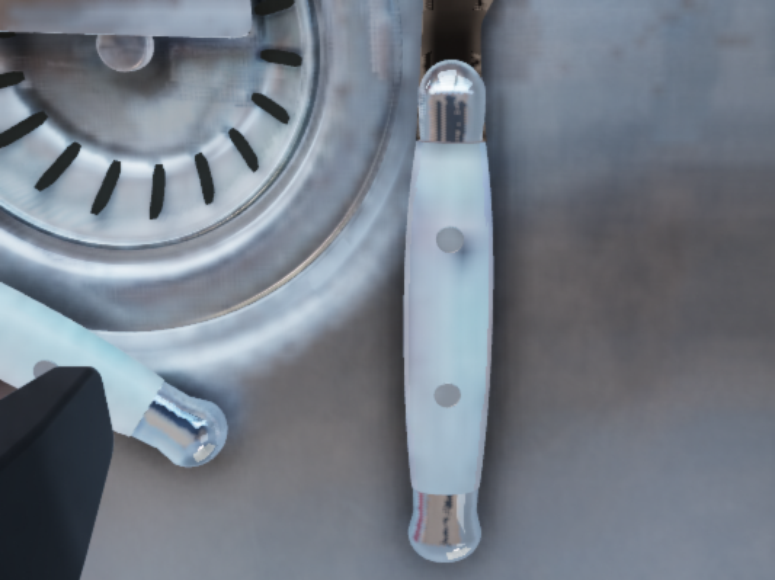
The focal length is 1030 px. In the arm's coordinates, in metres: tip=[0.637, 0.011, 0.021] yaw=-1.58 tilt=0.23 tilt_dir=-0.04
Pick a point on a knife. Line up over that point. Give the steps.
Knife: pixel (438, 311)
Going straight down, the gripper lands at: (457, 222)
Gap right in the image: about -0.003 m
Gap up in the image: about -0.017 m
Image right, in the arm's axes = (cos(yaw), sin(yaw)) = (cos(-1.58), sin(-1.58)) = (-0.009, -1.000)
Image up, in the arm's axes = (-sin(yaw), cos(yaw)) = (1.000, -0.009)
Move = gap right * image right + gap up * image up = -0.003 * (-0.009, -1.000) + (-0.017) * (1.000, -0.009) = (-0.017, 0.003) m
Target = tip + move = (0.637, 0.011) + (-0.017, 0.003) = (0.620, 0.014) m
Distance to move = sqrt((-0.017)^2 + 0.003^2) = 0.017 m
Lined up before the move (within 0.02 m)? 0.017 < 0.02, so yes
